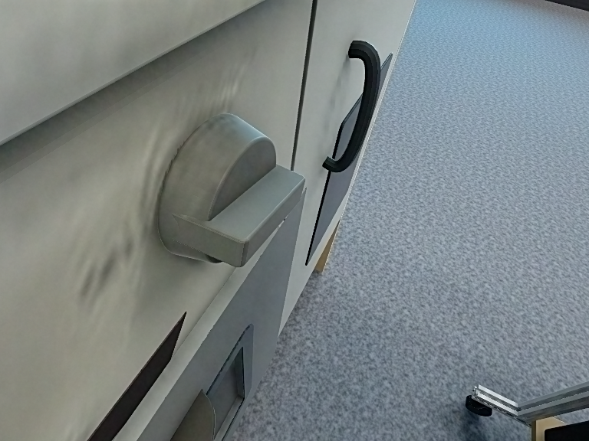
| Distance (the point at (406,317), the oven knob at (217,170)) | 71.4 cm |
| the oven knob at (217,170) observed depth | 7.5 cm |
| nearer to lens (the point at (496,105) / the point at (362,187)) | the point at (362,187) |
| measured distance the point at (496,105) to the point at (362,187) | 81.8 cm |
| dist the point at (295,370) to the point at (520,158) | 103.4 cm |
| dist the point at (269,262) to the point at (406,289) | 64.3 cm |
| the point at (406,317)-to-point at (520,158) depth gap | 41.3 cm |
